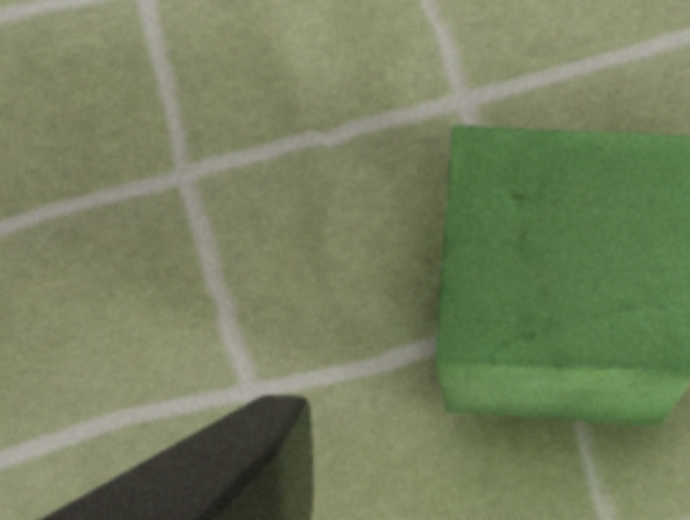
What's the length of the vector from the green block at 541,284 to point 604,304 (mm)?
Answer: 9 mm
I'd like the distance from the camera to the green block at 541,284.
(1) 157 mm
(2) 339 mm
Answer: (1)
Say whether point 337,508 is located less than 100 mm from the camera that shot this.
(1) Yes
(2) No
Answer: (2)
